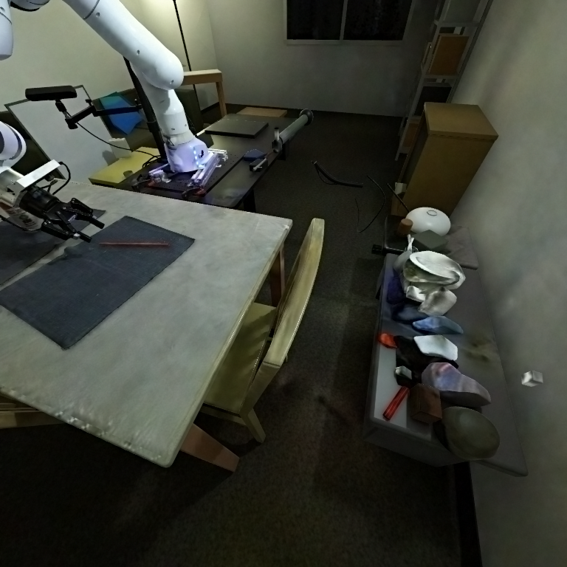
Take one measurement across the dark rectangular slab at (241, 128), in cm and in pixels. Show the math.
Real span ~ 34.9 cm
Opposite edges: (210, 126), (262, 130)
Span in the image = sqrt((262 - 210)**2 + (130 - 126)**2) = 52 px
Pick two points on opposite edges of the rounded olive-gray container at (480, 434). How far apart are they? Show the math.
Real span ~ 13.3 cm
Opposite edges: (452, 453), (483, 414)
Span in the image = sqrt((483 - 452)**2 + (453 - 414)**2) = 50 px
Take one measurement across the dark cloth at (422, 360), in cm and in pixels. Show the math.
Real span ~ 16.9 cm
Opposite edges: (395, 362), (447, 359)
Span in the image = sqrt((447 - 395)**2 + (362 - 359)**2) = 52 px
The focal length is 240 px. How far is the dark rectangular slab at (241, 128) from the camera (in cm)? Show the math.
Distance from the camera = focal length * real span / span in the image = 240 * 34.9 / 52 = 161.1 cm
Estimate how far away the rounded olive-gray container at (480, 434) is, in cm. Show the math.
Distance from the camera = focal length * real span / span in the image = 240 * 13.3 / 50 = 63.8 cm
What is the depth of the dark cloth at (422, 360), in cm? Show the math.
Distance from the camera = focal length * real span / span in the image = 240 * 16.9 / 52 = 78.0 cm
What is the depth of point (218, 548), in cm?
85.2
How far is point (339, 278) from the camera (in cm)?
168.6
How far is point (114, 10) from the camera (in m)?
0.678
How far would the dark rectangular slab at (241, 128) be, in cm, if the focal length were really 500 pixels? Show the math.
Distance from the camera = focal length * real span / span in the image = 500 * 34.9 / 52 = 335.6 cm
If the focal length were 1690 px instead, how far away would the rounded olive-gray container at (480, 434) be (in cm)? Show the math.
Distance from the camera = focal length * real span / span in the image = 1690 * 13.3 / 50 = 449.5 cm
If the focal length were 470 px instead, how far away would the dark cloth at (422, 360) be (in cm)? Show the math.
Distance from the camera = focal length * real span / span in the image = 470 * 16.9 / 52 = 152.7 cm
